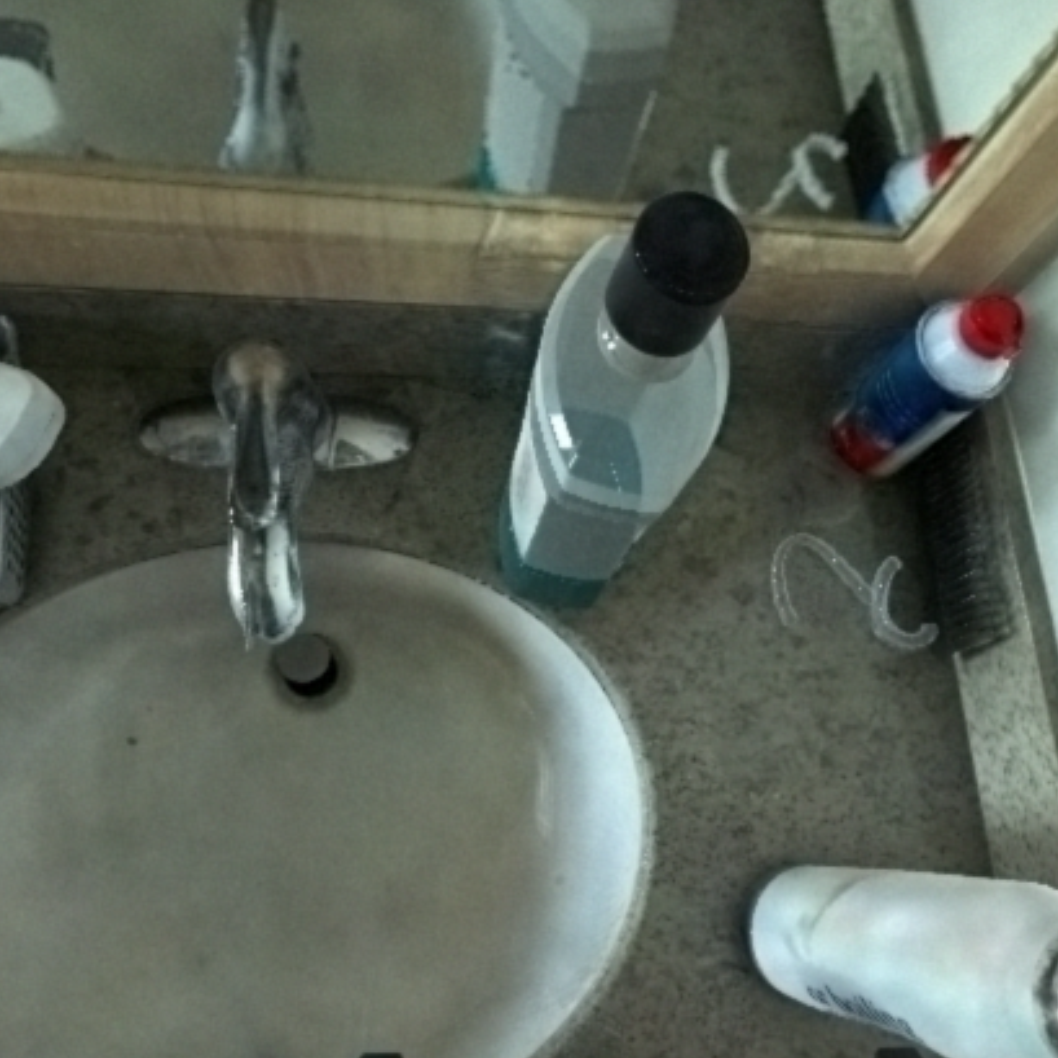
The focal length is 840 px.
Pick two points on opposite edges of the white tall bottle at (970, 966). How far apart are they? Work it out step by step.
Actual span ≈ 7.1 cm
Edge pixels: (935, 1049), (1008, 879)
Apparent span = √((1008 - 935)² + (1049 - 879)²) = 185 px
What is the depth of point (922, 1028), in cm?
32.4
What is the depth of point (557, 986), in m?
0.517
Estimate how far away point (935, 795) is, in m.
0.553
